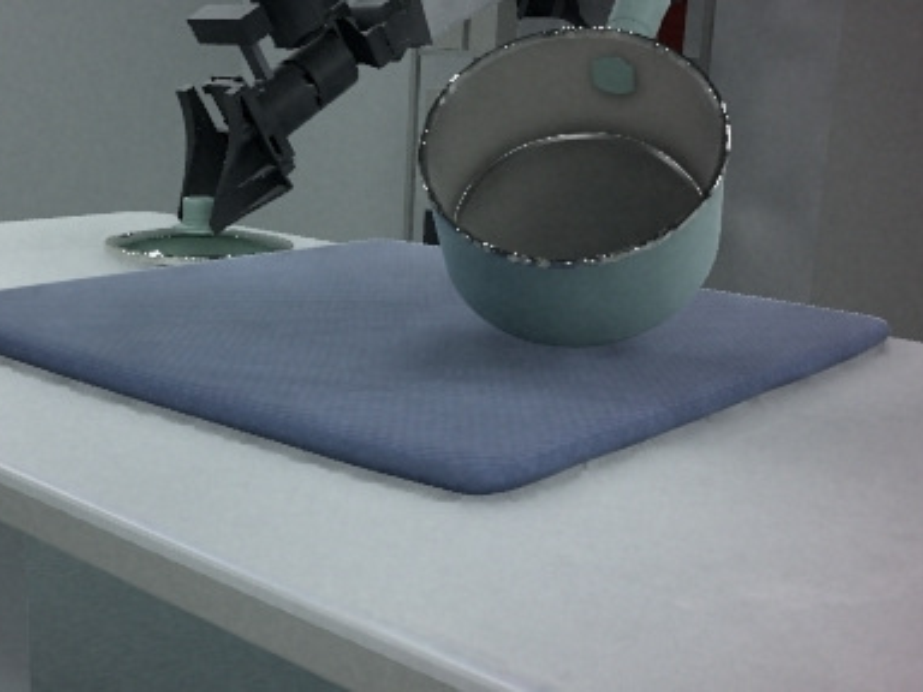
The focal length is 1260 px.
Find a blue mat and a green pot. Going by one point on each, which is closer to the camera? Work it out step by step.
Blue mat: pixel (460, 383), depth ≈ 64.0 cm
Green pot: pixel (525, 205), depth ≈ 78.7 cm
Comparison: 64.0 < 78.7
Answer: blue mat
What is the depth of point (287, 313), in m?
0.794
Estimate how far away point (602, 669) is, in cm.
37.7
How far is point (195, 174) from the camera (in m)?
1.137
